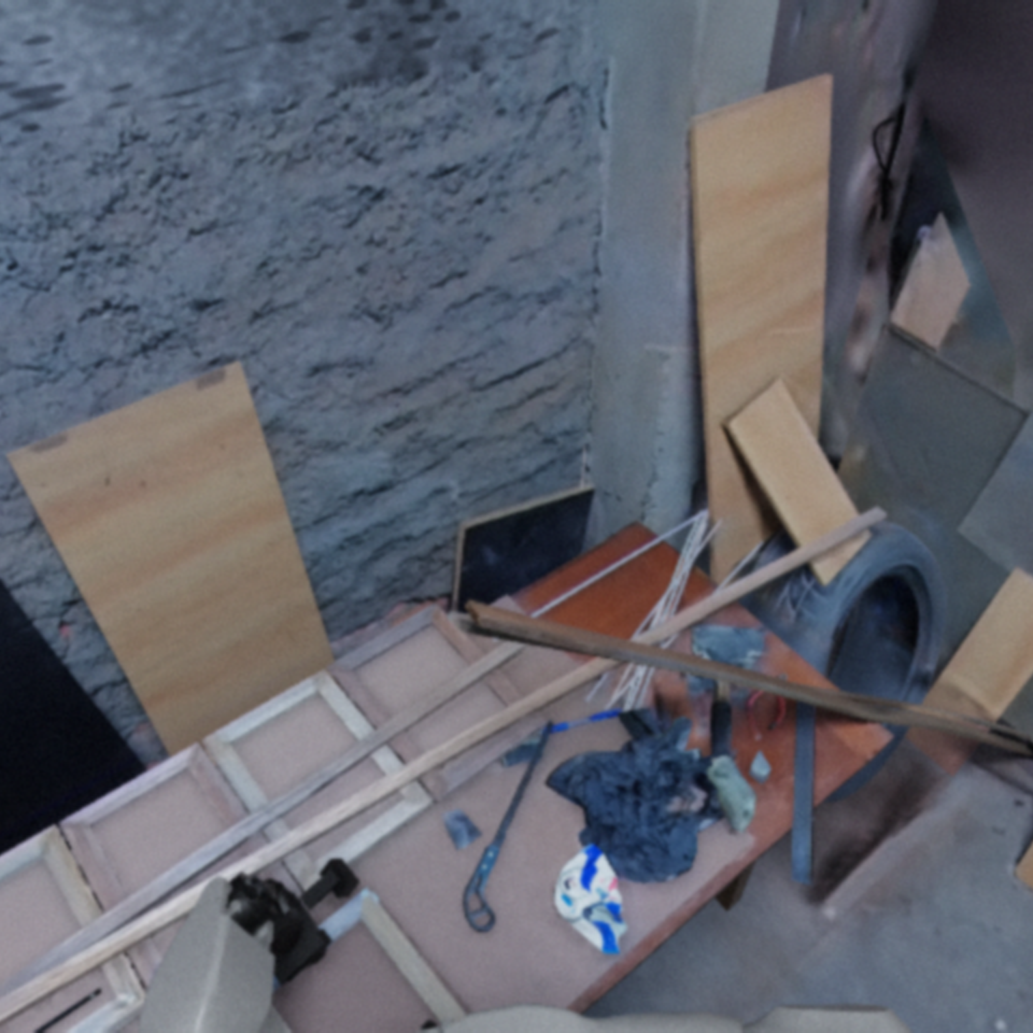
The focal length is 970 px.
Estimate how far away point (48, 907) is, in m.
1.282
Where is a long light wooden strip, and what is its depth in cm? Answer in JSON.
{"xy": [261, 861], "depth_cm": 131.5}
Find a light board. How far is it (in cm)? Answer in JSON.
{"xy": [801, 506], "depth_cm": 185.9}
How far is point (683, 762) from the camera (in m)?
1.423
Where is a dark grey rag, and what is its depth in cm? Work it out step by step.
Pixel: (655, 786)
Edges: (579, 843), (737, 750)
Size in the image = √((737 − 579)² + (843 − 750)²) = 183 px
Physical size ≈ 28.1 cm
Distance from the camera = focal length × physical size / size in the image = 970 × 28.1 / 183 = 148.9 cm
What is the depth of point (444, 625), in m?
1.629
